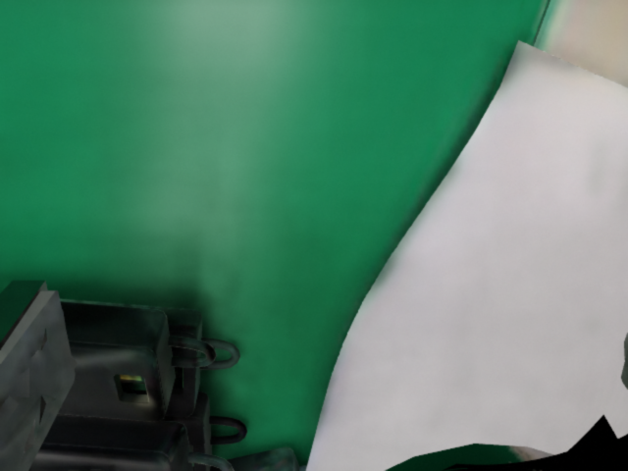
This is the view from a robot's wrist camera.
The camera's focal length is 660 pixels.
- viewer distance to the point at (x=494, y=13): 18.6 cm.
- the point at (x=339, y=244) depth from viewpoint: 21.9 cm.
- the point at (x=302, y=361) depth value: 23.9 cm.
